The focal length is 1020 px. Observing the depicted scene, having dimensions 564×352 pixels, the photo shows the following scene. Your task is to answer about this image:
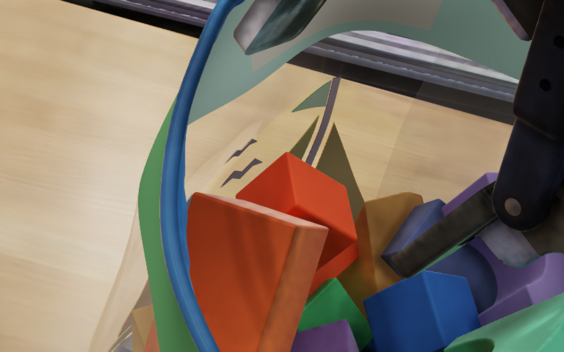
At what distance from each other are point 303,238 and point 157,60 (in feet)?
1.344

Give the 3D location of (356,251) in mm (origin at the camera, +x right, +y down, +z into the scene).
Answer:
(37, 38, 514)

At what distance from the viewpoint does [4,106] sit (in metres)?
0.701

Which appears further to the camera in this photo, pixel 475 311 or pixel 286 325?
pixel 475 311

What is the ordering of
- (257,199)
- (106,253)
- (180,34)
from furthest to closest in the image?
(180,34)
(106,253)
(257,199)

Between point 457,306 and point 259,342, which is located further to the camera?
point 457,306

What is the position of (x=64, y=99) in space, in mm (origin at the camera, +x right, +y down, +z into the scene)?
(-152, -54, 715)

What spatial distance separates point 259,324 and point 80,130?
37.8 centimetres

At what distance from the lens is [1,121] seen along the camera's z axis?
69.2 centimetres

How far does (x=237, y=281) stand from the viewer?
356mm

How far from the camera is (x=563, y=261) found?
455 mm

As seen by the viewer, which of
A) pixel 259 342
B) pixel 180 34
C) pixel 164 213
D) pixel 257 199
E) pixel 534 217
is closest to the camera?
pixel 534 217

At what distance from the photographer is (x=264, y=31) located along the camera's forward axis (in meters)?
0.252

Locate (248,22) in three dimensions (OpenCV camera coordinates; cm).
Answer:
(-0.8, -3.8, 25.1)

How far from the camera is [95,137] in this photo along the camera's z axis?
27.47 inches

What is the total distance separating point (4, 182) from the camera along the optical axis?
25.96 inches

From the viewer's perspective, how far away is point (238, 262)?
1.171 feet

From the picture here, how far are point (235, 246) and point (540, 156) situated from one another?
172 millimetres

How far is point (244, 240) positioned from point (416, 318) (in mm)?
123

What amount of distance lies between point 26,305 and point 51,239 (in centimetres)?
5.0

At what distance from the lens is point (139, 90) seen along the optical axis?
0.734m

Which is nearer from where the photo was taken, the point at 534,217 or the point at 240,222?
the point at 534,217

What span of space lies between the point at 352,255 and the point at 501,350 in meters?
0.156
